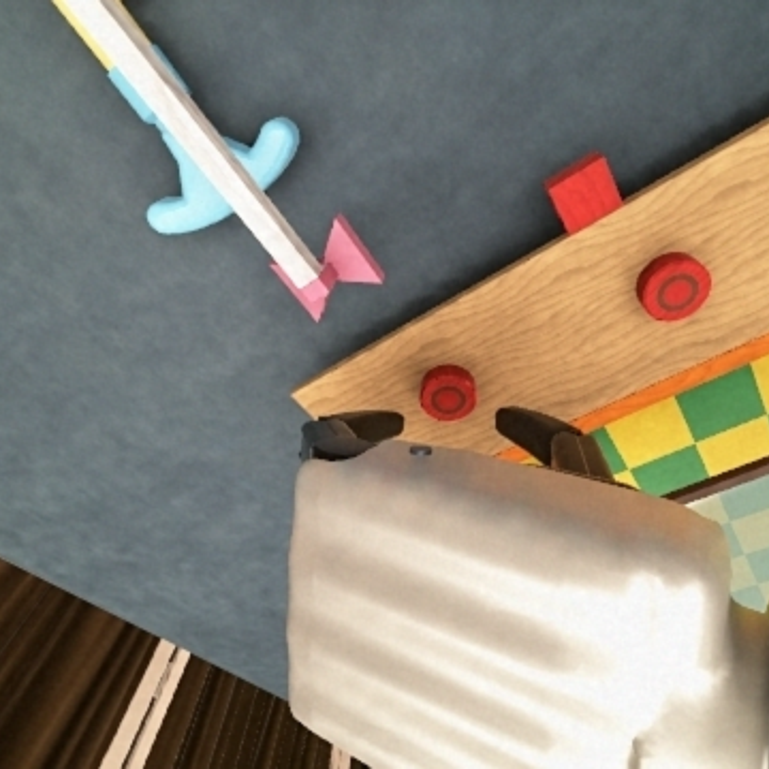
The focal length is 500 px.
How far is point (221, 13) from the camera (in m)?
0.188
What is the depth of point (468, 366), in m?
0.227
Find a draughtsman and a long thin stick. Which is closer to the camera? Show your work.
Draughtsman: pixel (443, 383), depth ≈ 21.9 cm
Long thin stick: pixel (110, 26), depth ≈ 12.5 cm
Comparison: 12.5 < 21.9
Closer to the camera: long thin stick
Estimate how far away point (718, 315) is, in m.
0.212
